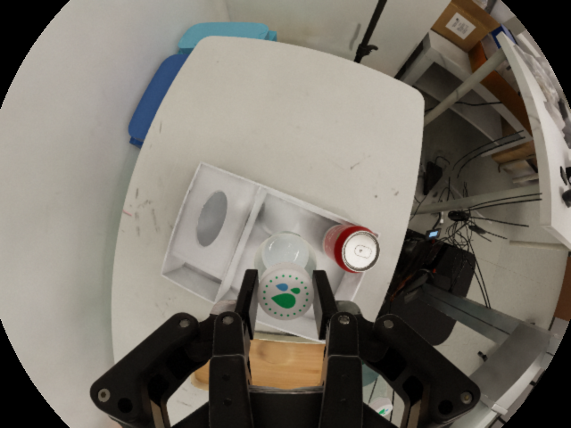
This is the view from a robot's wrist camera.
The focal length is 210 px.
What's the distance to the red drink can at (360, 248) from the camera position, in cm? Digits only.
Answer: 25.6
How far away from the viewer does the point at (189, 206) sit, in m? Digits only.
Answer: 0.297
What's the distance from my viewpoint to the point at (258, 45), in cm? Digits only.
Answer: 38.6
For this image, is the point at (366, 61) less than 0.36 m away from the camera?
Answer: No.
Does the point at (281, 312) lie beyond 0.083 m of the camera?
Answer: Yes.
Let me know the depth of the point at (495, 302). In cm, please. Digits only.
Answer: 88.7
